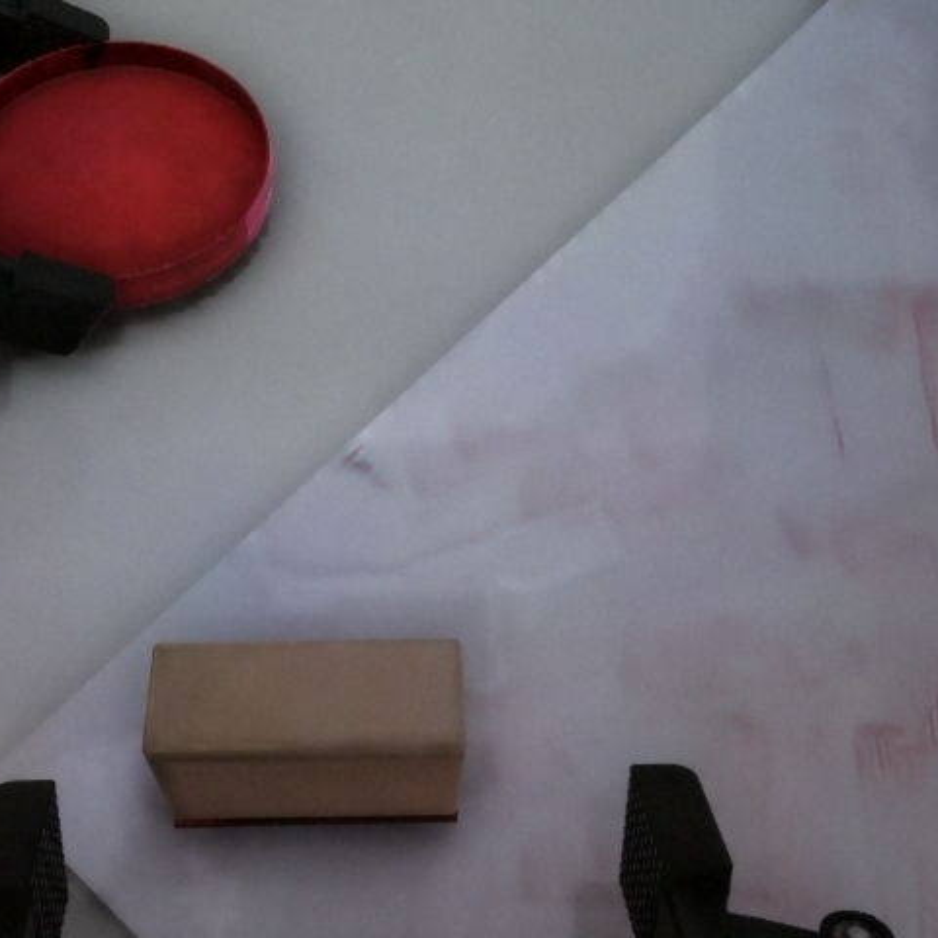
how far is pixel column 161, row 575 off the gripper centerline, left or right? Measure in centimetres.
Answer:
Close to 3.0 centimetres to the left.
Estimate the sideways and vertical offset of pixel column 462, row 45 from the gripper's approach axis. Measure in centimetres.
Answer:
Move the gripper 3.1 centimetres to the right and 6.4 centimetres up.
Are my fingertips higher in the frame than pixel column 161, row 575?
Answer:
No.
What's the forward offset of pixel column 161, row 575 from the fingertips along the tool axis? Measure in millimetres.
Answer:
81 millimetres or so.
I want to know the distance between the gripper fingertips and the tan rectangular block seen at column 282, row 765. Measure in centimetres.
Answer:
It's 2.9 centimetres.
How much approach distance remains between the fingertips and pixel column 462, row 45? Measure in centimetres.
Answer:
Roughly 18.9 centimetres ahead of the tips.
